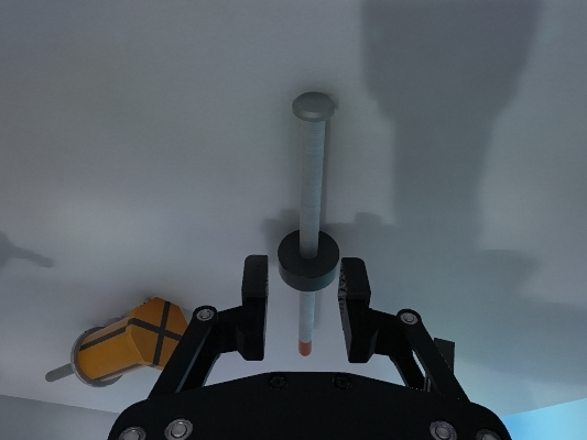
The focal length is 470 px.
[request] Based on this photo, what's the distance between the orange cylinder near (145, 341) and the point at (343, 150)? A rough figure will do. Don't use digits.
[reply] sixteen centimetres
[request] Give me the depth of the orange cylinder near (145, 341). A rough figure will do. Don't use digits.
[reply] twenty-six centimetres
[request] what's the real distance the point at (517, 95) to the point at (218, 73)
A rough figure will do. Don't use digits.
[reply] ten centimetres
